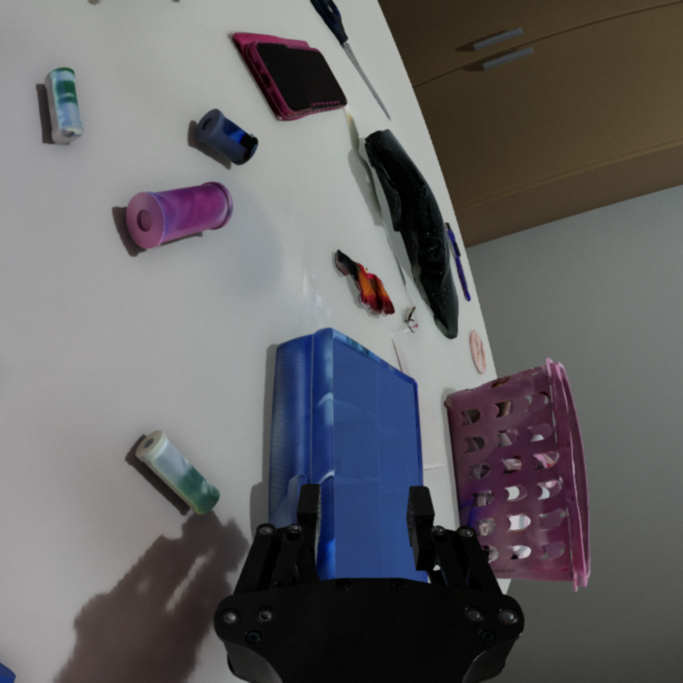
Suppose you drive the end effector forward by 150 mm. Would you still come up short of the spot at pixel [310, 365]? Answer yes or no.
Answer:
No
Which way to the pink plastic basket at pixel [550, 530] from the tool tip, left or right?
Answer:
right
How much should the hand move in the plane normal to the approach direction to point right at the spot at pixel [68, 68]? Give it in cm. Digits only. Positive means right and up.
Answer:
(-13.3, 18.9)
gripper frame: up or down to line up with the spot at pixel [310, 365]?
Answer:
up
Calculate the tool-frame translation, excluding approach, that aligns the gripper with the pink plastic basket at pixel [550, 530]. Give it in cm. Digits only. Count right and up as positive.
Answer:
(19.4, -19.1)
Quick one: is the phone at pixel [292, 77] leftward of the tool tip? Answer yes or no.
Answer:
Yes
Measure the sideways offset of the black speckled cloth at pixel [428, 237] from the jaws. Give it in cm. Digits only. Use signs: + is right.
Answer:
7.3
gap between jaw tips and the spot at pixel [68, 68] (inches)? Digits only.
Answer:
9.2
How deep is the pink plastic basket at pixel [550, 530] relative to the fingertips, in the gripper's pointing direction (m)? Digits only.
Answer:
0.164
